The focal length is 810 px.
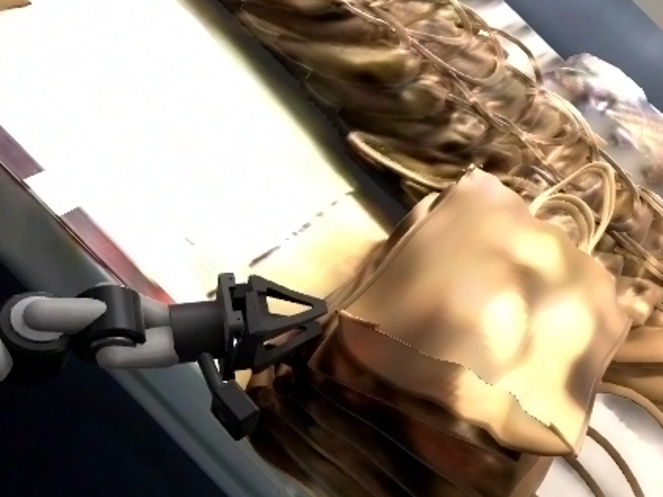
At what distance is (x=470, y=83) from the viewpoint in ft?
4.059

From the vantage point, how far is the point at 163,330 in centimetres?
78.4

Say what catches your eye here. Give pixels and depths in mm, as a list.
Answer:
- bag [367,68]: 1233 mm

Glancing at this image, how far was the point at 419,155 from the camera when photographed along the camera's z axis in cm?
121.9

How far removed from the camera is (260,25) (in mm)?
1312

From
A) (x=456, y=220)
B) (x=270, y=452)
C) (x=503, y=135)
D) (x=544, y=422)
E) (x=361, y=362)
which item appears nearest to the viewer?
(x=544, y=422)

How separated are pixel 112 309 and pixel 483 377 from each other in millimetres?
337

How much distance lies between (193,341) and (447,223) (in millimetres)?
323

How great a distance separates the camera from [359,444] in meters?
0.848

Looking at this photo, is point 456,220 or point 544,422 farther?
point 456,220

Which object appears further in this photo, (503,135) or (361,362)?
(503,135)

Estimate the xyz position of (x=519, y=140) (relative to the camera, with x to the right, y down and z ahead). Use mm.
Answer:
(296, -169, 1236)

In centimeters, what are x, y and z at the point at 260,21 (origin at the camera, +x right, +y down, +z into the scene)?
(-10.1, -35.2, 130.1)

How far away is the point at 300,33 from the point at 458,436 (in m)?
0.735

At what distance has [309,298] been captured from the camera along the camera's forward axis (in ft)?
2.703

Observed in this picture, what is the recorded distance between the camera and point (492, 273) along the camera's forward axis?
2.947 feet

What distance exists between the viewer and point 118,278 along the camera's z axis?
963mm

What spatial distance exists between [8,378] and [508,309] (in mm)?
466
